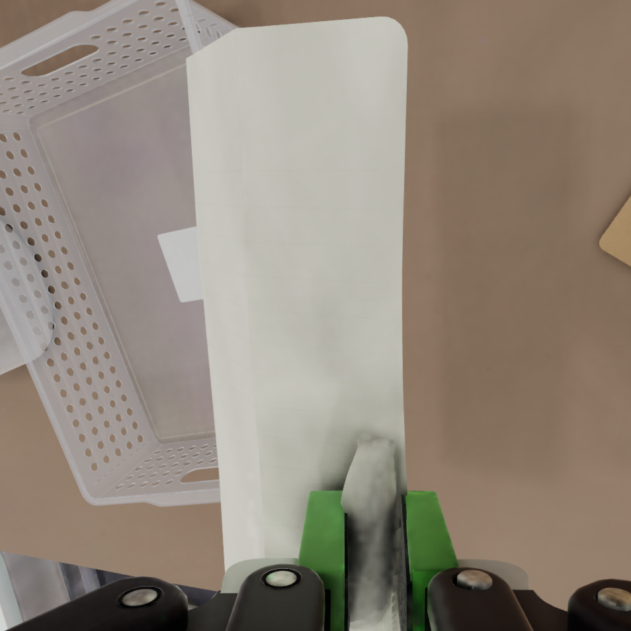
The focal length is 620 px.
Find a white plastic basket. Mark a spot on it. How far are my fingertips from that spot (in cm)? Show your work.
Where the fingertips would meet: pixel (373, 537), depth ≈ 13.3 cm
White plastic basket: pixel (108, 160), depth ≈ 43.9 cm
Ahead = object depth - fingertip depth = 43.9 - 13.3 = 30.6 cm
Right of the fingertips ≈ -18.4 cm
Down from the fingertips ≈ -16.9 cm
Total distance = √(ahead² + right² + down²) = √(30.6² + (-18.4)² + (-16.9)²) = 39.5 cm
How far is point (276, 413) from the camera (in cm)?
13.2
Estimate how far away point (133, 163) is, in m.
0.432
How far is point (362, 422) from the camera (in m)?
0.127
